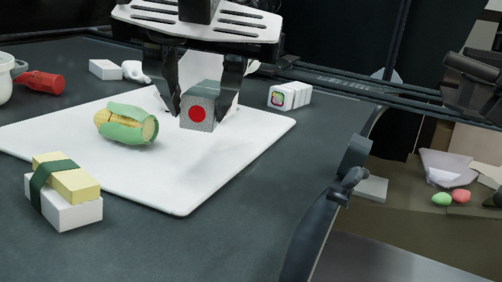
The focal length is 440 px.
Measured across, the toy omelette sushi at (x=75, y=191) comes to 5.0 centimeters.
